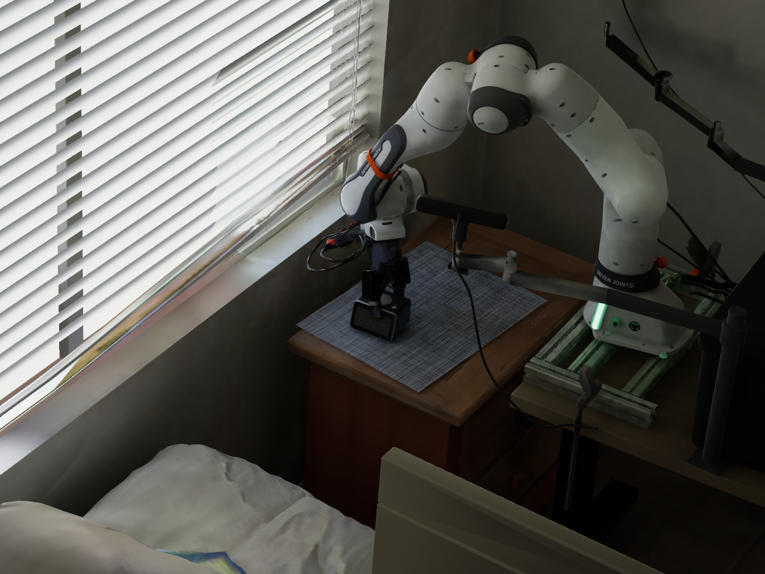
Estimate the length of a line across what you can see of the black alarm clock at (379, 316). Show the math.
Real size ≈ 10.0 cm
Edge pixels: (373, 335), (389, 291)
Size in the image = √((389 - 373)² + (335 - 291)²) = 47 px
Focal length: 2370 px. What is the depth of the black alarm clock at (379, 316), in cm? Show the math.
Depth = focal length · real size / size in the image = 2370 · 10.0 / 47 = 504.3 cm
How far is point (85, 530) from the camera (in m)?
4.033
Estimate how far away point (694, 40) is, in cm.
513.1
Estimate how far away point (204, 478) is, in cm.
456.0
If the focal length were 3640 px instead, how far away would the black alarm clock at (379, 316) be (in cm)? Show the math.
Depth = focal length · real size / size in the image = 3640 · 10.0 / 47 = 774.5 cm
